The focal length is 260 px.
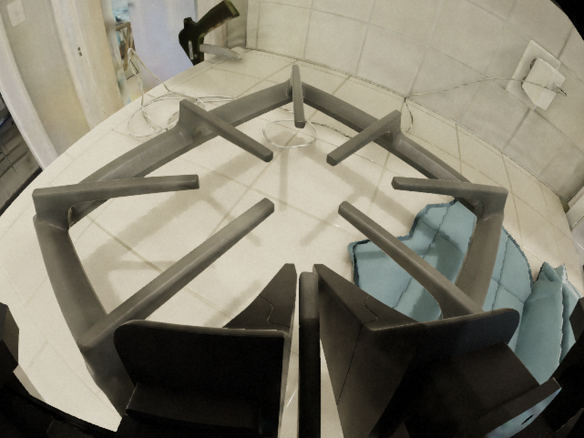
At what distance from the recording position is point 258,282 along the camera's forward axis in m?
0.192

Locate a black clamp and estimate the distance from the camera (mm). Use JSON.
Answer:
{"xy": [199, 30], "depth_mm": 396}

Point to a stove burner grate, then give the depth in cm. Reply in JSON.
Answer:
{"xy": [469, 289], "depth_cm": 12.2}

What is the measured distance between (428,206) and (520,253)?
0.472 feet

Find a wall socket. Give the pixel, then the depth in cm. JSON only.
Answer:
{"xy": [520, 74], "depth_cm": 27.9}

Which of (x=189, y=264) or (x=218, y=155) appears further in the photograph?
(x=218, y=155)

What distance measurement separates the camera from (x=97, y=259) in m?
0.180

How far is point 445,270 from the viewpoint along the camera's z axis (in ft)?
0.688

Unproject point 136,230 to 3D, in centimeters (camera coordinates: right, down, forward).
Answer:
(-13.5, 1.0, 20.2)

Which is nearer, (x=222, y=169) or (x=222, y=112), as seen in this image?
(x=222, y=112)

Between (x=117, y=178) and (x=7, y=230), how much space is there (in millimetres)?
216

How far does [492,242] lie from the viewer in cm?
14.3

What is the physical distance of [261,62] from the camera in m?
0.441

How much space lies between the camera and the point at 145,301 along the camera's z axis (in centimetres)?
7.7

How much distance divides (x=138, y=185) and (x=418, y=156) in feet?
0.635

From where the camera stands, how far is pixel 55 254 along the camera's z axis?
10.0 cm

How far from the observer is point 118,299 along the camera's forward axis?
16.5cm

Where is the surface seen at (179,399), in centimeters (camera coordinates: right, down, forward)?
(-1.9, 3.1, 3.5)

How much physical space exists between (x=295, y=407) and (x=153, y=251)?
6.29 inches
